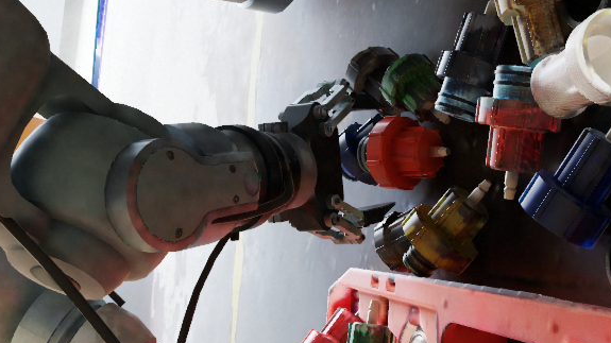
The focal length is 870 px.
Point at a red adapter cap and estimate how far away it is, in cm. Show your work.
Position in the image: (399, 141)
Opposite edges: (375, 125), (427, 177)
Size in pixels = √((427 − 375)² + (177 − 125)²) = 74 px
Actual size ≈ 6.0 cm
Depth = focal length × actual size / size in pixels = 870 × 6.0 / 74 = 70.5 cm
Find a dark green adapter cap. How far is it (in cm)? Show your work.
Position in the image: (401, 84)
Opposite edges: (402, 56), (419, 121)
Size in pixels = √((419 − 402)² + (121 − 56)²) = 67 px
Actual size ≈ 5.5 cm
Depth = focal length × actual size / size in pixels = 870 × 5.5 / 67 = 71.4 cm
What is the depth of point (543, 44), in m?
0.541
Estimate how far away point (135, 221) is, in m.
0.416
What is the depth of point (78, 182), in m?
0.421
